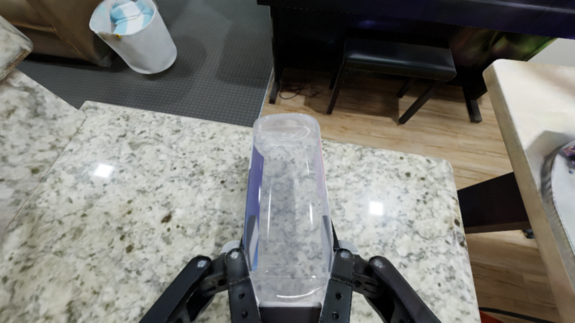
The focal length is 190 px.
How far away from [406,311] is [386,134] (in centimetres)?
134.5

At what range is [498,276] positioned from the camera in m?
0.95

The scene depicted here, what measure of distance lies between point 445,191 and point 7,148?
0.47 m

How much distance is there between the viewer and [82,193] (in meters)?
0.22

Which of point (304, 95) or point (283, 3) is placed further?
point (304, 95)

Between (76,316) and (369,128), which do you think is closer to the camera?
(76,316)

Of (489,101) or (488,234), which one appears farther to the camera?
(489,101)

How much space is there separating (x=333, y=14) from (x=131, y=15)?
4.107 feet

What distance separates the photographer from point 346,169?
0.779 feet

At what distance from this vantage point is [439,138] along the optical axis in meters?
1.27

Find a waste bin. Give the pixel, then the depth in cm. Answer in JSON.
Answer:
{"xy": [138, 42], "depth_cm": 116.3}

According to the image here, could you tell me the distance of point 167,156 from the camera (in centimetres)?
23.9

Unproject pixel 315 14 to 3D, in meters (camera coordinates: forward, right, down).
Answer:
(1.203, 0.172, -0.909)

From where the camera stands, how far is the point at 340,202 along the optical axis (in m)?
0.22

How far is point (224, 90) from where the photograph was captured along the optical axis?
1392 mm

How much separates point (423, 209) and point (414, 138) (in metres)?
1.25

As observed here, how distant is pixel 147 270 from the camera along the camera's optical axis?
190 millimetres

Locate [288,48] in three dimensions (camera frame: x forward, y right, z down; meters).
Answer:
(1.423, 0.010, -0.829)
